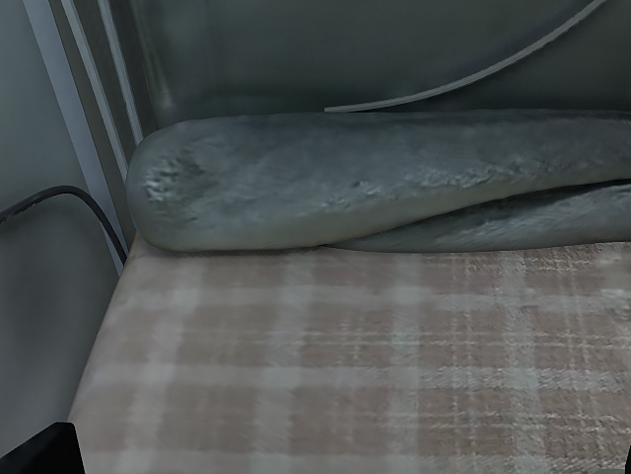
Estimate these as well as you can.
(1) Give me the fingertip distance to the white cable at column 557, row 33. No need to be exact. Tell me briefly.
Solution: Looks like 10 inches.
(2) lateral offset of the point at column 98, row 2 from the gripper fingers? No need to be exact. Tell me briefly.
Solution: Probably 4 inches to the left.
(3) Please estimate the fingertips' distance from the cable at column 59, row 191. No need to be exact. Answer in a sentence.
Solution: I'd put it at 12 inches.
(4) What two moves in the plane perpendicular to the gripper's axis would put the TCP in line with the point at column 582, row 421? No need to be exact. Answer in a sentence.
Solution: The gripper should go 4 inches to the right and 4 inches down.
